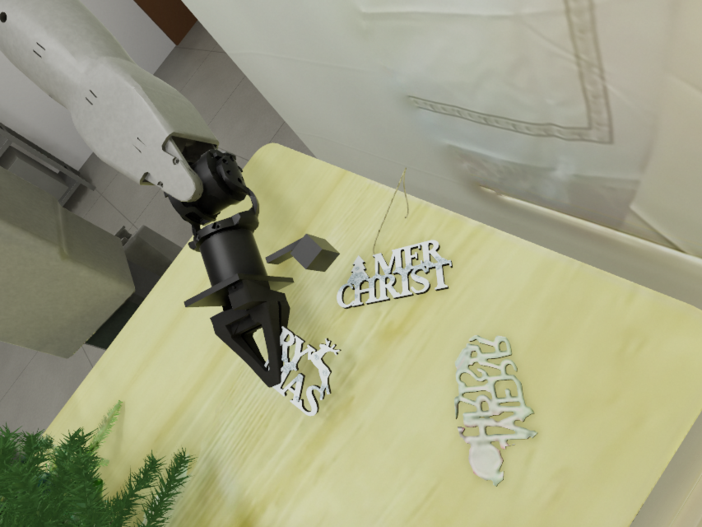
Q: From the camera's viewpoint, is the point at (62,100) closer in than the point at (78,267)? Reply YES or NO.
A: YES
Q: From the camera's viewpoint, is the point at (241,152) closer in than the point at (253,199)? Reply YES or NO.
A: NO
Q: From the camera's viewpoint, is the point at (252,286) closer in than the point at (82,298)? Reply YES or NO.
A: YES
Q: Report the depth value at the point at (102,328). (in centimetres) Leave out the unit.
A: 66.8
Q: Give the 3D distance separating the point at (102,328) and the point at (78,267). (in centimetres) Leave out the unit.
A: 14.4
